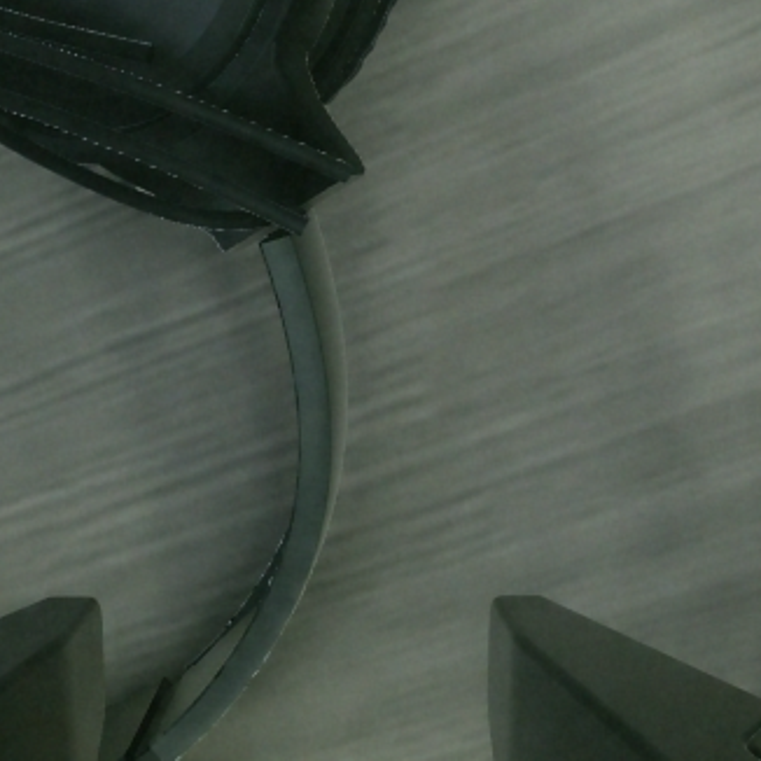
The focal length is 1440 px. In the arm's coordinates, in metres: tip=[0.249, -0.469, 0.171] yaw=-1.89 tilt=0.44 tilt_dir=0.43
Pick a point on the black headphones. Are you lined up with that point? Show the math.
Black headphones: at (220, 122)
Where the gripper would land: (513, 589)
Offset right in the picture ≈ -0.025 m
Offset up in the picture ≈ 0.058 m
Picture right, in the arm's axes = (cos(yaw), sin(yaw)) = (cos(-1.89), sin(-1.89)) = (-0.314, -0.949)
Picture up, in the arm's axes = (-sin(yaw), cos(yaw)) = (0.949, -0.314)
Move = offset right * picture right + offset up * picture up = -0.025 * (-0.314, -0.949) + 0.058 * (0.949, -0.314) = (0.063, 0.006) m
New position = tip + move = (0.249, -0.469) + (0.063, 0.006) = (0.312, -0.463) m
Distance to move = sqrt(0.063^2 + 0.006^2) = 0.063 m
Lined up (within 0.02 m)? 0.063 >= 0.02, so no
